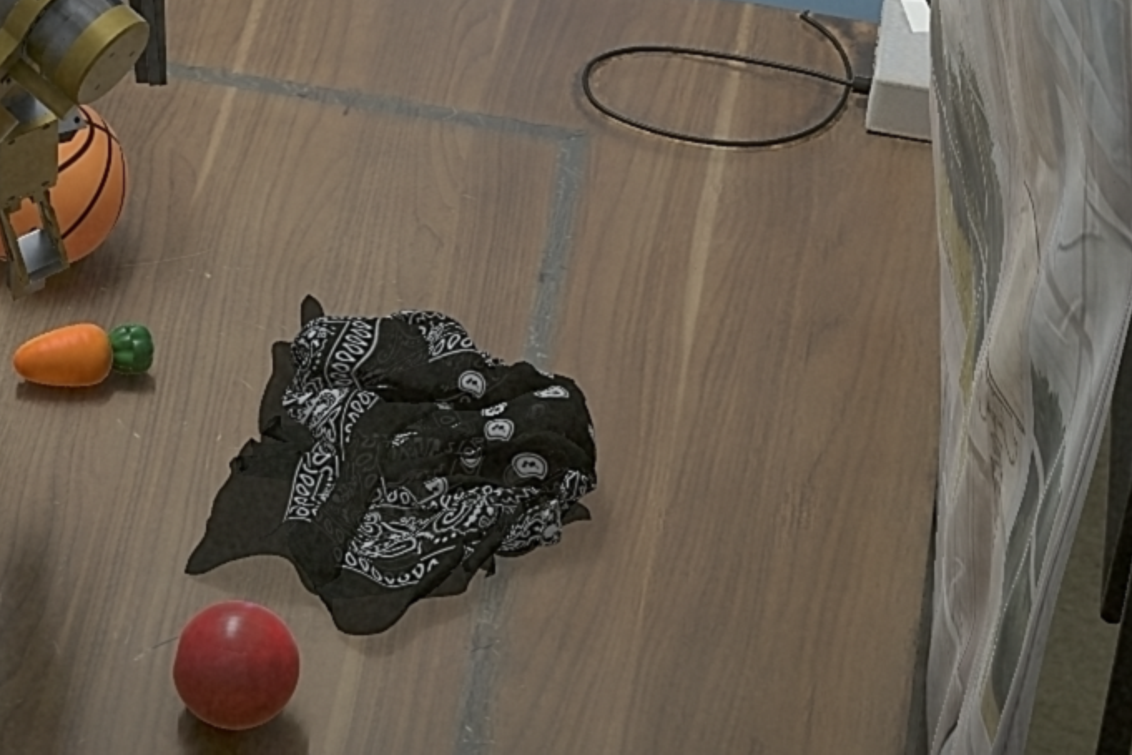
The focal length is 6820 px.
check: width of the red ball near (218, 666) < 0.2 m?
yes
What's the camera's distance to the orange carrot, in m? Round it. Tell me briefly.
It's roughly 4.4 m from the lens.
